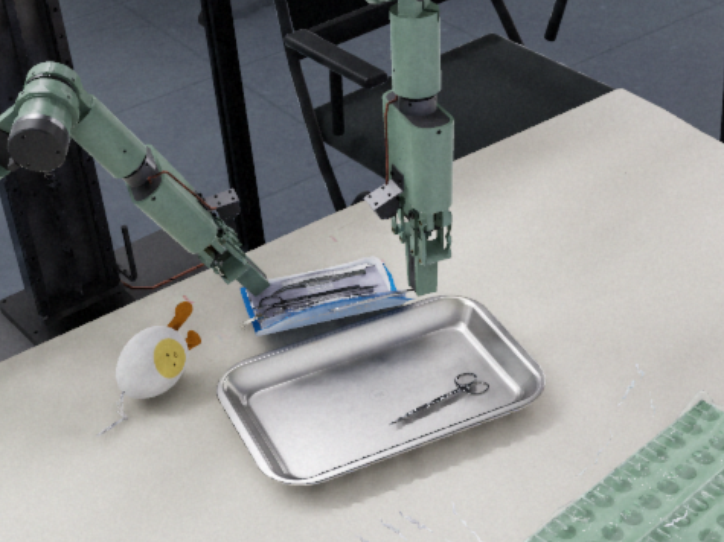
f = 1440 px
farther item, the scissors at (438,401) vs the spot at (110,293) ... The spot at (110,293).
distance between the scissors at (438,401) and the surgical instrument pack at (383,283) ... 0.7 feet.
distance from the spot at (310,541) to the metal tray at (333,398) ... 0.7 feet.
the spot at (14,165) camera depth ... 4.6 feet.
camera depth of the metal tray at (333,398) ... 4.9 feet.
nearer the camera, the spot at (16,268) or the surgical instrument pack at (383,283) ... The surgical instrument pack at (383,283).
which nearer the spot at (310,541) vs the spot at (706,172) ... The spot at (310,541).
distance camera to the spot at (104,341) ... 5.3 feet.
